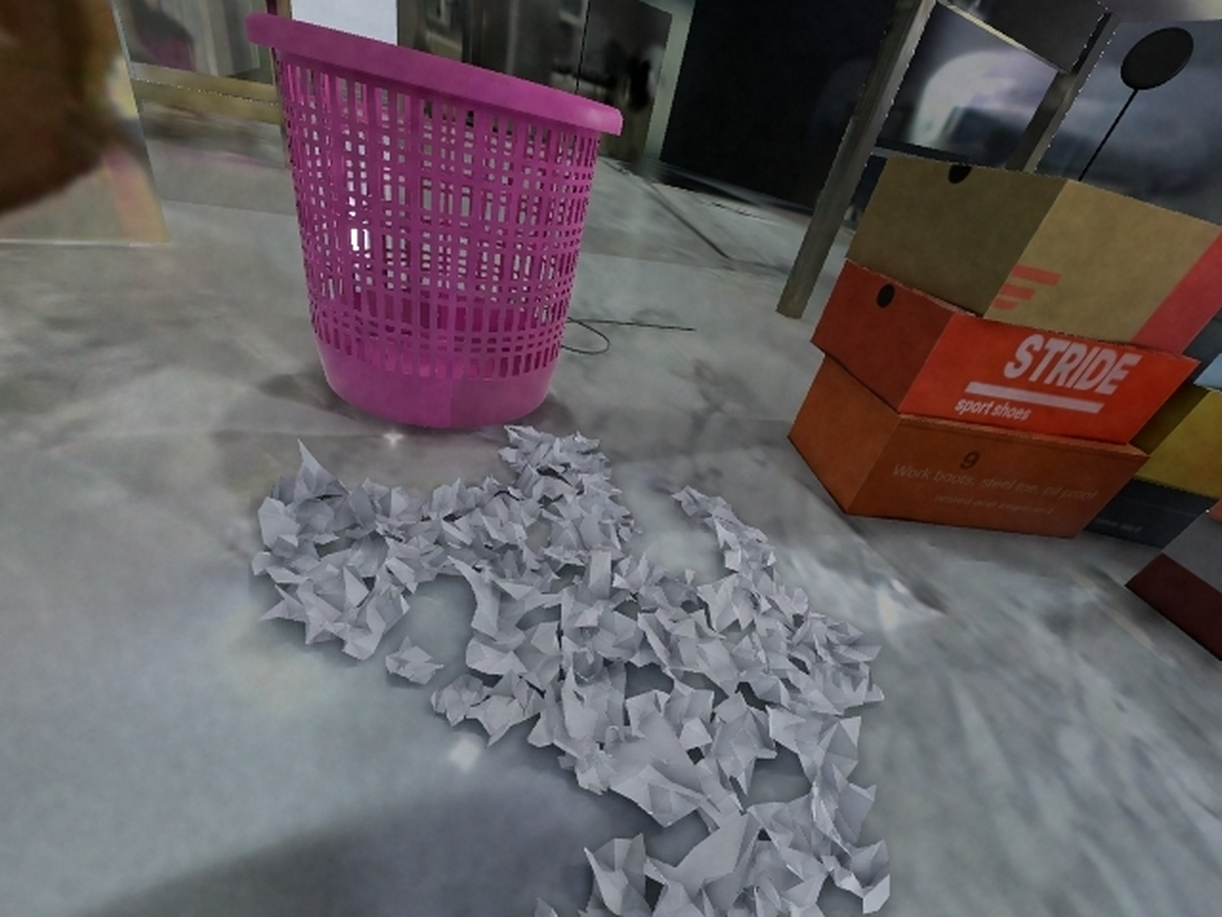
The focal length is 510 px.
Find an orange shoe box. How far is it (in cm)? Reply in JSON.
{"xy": [1066, 394], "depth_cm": 53.6}
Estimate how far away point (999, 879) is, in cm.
29.3
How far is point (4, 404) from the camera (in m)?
0.444
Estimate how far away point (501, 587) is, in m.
0.376
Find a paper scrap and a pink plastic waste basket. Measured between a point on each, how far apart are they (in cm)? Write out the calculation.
Paper scrap: pixel (659, 717), depth: about 31.6 cm
Pink plastic waste basket: pixel (411, 348), depth: about 48.2 cm
Offset across the image: about 34.6 cm
Depth offset = 48.2 - 31.6 = 16.6 cm
Total distance = sqrt(offset across the image^2 + depth offset^2) = sqrt(34.6^2 + 16.6^2) = 38.4 cm
